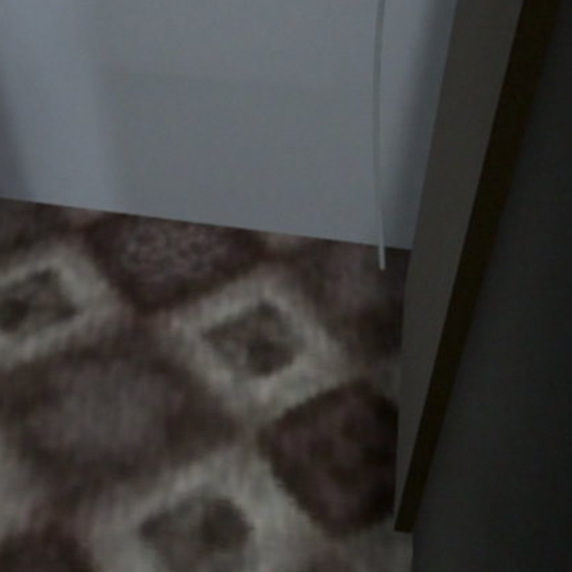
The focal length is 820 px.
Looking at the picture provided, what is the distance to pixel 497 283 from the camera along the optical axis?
50.4cm

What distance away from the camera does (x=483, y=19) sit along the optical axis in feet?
1.814

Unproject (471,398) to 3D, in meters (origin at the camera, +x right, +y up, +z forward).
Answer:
(0.123, -0.075, 0.552)

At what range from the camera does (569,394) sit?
321 mm

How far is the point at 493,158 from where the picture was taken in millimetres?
480

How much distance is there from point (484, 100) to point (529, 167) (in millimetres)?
78

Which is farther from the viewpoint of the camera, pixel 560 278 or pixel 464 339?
pixel 464 339

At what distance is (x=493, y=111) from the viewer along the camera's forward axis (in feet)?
1.533

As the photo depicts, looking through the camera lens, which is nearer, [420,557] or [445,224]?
[445,224]

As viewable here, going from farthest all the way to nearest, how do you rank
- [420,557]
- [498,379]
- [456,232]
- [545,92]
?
[420,557] → [456,232] → [498,379] → [545,92]

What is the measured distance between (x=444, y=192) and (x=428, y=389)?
16.3cm

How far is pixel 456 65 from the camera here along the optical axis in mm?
697

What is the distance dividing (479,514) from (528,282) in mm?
147

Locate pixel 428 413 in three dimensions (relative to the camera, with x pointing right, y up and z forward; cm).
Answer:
(11.4, -10.3, 66.8)

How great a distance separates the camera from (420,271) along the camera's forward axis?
2.737 ft

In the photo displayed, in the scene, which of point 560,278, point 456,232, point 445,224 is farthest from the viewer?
point 445,224

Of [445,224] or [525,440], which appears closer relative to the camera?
[525,440]

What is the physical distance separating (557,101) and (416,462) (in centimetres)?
40.6

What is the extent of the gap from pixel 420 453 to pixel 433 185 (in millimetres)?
253

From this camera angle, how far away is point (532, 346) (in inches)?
15.49

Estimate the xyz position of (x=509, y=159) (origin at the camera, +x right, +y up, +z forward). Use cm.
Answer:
(12.8, 7.3, 48.0)

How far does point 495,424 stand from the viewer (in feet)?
1.510

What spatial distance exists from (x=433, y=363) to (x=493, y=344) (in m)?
0.133
